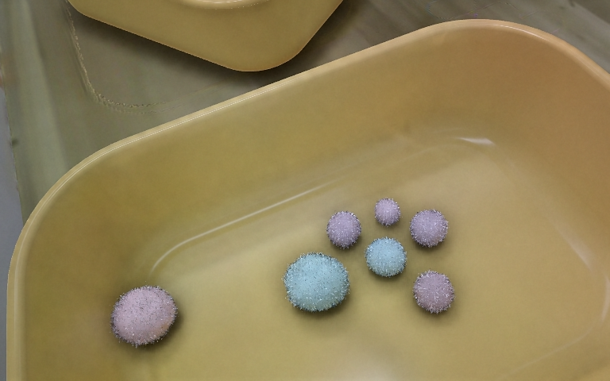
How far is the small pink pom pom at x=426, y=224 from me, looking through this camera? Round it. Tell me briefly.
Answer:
It's about 20 centimeters away.
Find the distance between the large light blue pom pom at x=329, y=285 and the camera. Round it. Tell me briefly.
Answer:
The camera is 18 centimeters from the large light blue pom pom at x=329, y=285.
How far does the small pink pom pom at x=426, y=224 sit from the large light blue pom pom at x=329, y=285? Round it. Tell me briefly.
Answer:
The distance is about 6 centimeters.
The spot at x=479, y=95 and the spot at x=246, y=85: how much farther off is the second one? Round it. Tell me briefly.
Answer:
About 6 centimeters.
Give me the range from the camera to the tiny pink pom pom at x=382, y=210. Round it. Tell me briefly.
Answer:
Roughly 21 centimeters from the viewpoint.
